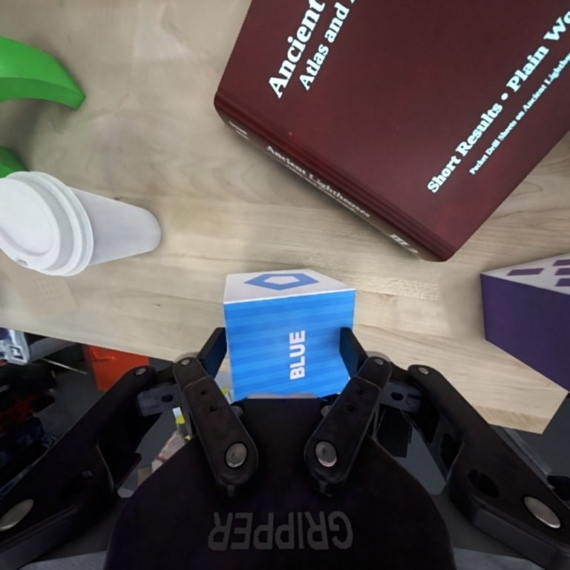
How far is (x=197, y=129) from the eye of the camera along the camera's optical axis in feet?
0.651

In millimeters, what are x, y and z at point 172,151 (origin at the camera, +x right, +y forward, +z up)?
(-126, 208, 149)

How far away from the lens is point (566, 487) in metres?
0.339

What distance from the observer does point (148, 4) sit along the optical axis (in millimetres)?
177

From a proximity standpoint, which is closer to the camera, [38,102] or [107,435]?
[107,435]

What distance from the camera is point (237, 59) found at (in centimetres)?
14.6

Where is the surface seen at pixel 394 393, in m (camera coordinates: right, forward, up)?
(0.054, 0.091, -0.053)

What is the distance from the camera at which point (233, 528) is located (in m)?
0.044

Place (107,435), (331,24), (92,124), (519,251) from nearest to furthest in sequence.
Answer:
(107,435)
(331,24)
(519,251)
(92,124)

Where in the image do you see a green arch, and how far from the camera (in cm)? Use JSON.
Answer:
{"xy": [48, 79], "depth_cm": 18.2}

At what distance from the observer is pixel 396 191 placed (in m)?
0.152

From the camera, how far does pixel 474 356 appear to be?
8.54 inches

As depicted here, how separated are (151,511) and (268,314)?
86 millimetres

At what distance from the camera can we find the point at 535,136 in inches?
5.21

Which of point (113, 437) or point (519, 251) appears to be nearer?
point (113, 437)

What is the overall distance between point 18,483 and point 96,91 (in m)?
0.336

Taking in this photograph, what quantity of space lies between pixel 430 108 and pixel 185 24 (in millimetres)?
238

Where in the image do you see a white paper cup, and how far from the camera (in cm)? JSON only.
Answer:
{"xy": [140, 235], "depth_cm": 20.5}

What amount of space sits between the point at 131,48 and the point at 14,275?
0.364 m
